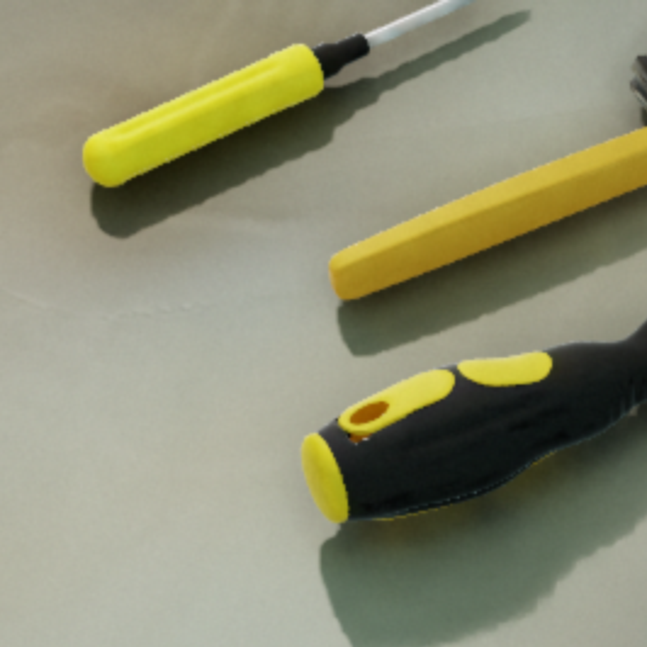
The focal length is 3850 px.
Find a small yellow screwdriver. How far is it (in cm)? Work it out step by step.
Pixel: (139, 149)
Opposite edges: (267, 56), (290, 106)
Apparent size = √((290 − 267)² + (106 − 56)²) = 55 px
True size ≈ 1.5 cm
Distance from the camera = focal length × true size / apparent size = 3850 × 1.5 / 55 = 105.0 cm
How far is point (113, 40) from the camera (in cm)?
105.2
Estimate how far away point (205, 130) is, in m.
1.020
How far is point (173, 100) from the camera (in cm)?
102.0
